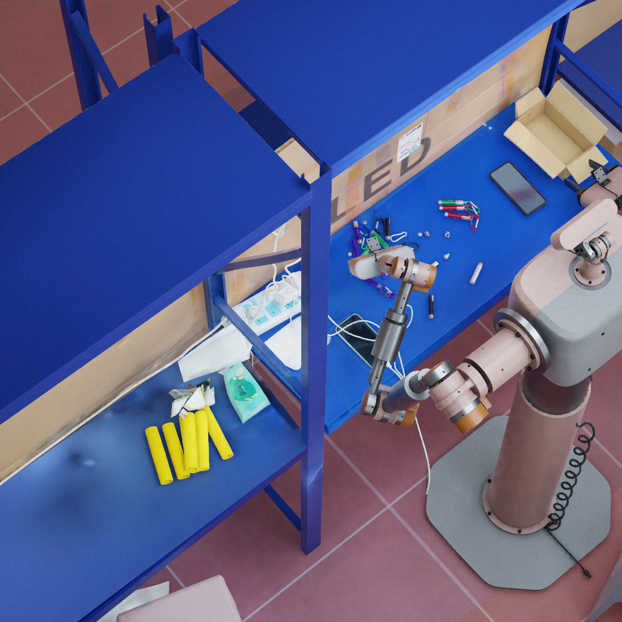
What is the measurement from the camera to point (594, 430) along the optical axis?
4174mm

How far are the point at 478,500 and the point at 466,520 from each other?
2.78 inches

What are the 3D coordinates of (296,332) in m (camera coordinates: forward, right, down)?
(4.217, -0.035, 0.053)

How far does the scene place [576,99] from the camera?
444.1 cm

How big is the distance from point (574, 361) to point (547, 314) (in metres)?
0.152

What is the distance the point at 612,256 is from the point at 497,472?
1.127m

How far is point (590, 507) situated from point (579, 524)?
0.200 ft

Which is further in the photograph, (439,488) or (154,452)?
(439,488)

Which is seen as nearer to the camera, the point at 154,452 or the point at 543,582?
the point at 154,452

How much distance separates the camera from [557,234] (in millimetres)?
3518

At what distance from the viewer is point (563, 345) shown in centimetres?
360.9

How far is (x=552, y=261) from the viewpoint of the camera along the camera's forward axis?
144.18 inches

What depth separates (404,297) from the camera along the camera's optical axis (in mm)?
3905

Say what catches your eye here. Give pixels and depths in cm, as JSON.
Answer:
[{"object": "yellow cylinder", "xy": [178, 467], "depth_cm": 405.2}, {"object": "green tissue pack", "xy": [237, 383], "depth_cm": 413.6}, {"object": "small cardboard box", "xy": [569, 153], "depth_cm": 448.6}, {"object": "phone", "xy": [509, 173], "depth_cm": 445.0}]

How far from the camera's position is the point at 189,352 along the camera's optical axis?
13.670 ft

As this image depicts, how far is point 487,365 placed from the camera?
3609mm

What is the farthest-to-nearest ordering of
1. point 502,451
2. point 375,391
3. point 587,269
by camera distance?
point 502,451 > point 375,391 > point 587,269

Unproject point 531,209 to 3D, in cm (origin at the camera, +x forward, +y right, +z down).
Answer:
(439.9, 56.9, -26.1)
